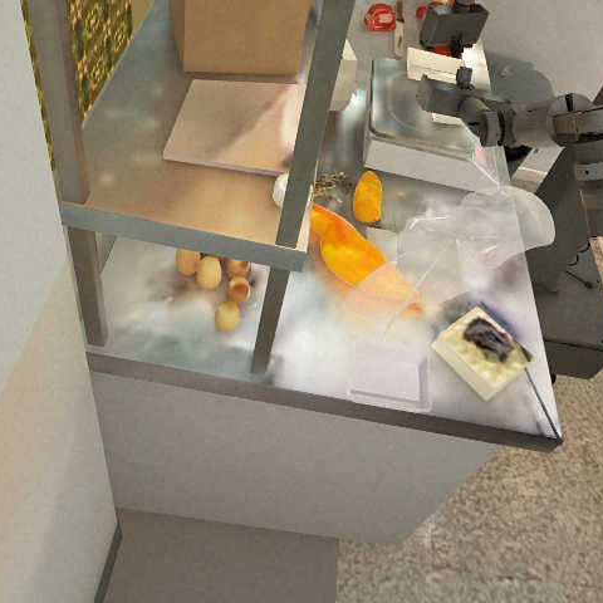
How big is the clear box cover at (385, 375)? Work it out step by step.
Real size: about 13.8 cm
Opposite edges: (348, 370), (430, 383)
Apparent size = sqrt((430 - 348)^2 + (383 - 370)^2) = 83 px
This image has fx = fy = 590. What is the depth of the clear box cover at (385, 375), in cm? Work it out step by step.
Depth = focal length * real size / apparent size = 590 * 13.8 / 83 = 98.1 cm
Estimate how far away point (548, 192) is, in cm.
160.0
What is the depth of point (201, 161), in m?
0.760
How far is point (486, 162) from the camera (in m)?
1.340
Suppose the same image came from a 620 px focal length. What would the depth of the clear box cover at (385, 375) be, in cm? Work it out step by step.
Depth = focal length * real size / apparent size = 620 * 13.8 / 83 = 103.1 cm
